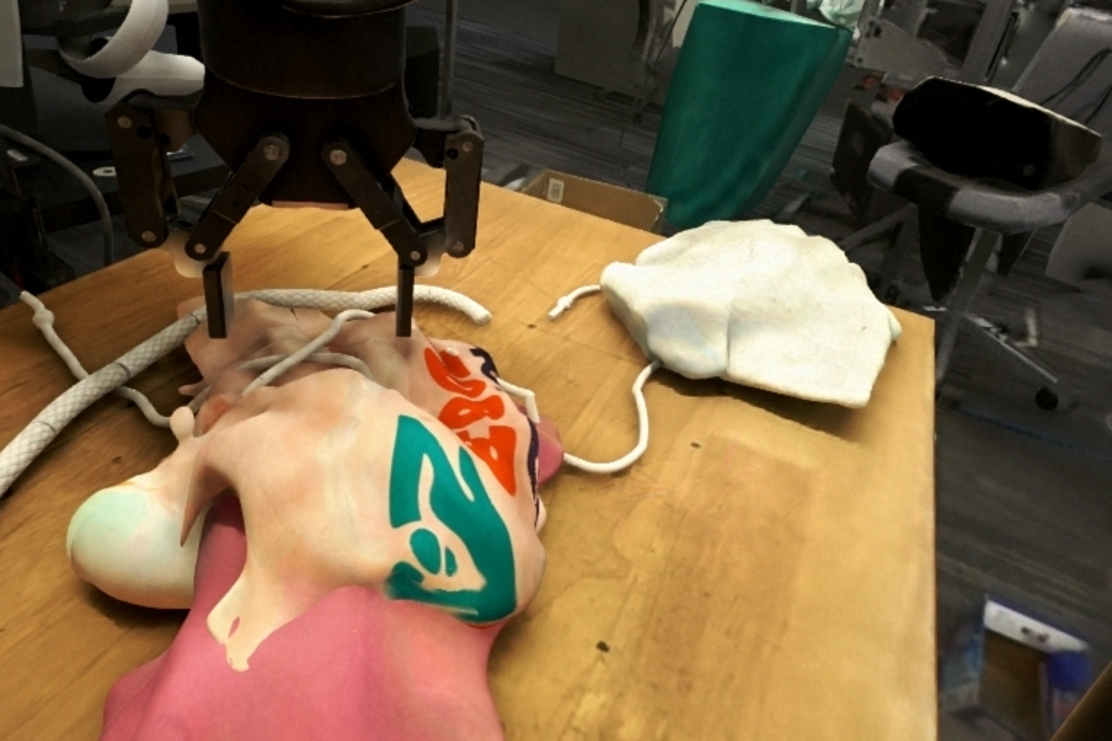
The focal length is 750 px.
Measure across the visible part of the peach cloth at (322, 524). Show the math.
Physical size ≈ 18.4 cm
Edge pixels: (237, 670), (433, 338)
Size in the image = √((433 - 237)² + (670 - 338)²) = 386 px
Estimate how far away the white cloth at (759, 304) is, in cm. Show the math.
Physical size ≈ 24.5 cm
Edge pixels: (600, 275), (900, 330)
Size in the image = √((900 - 600)² + (330 - 275)²) = 305 px
Distance = focal length × physical size / size in the image = 750 × 24.5 / 305 = 60.2 cm
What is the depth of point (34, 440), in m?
0.380
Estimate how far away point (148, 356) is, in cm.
45.3
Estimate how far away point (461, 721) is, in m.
0.275
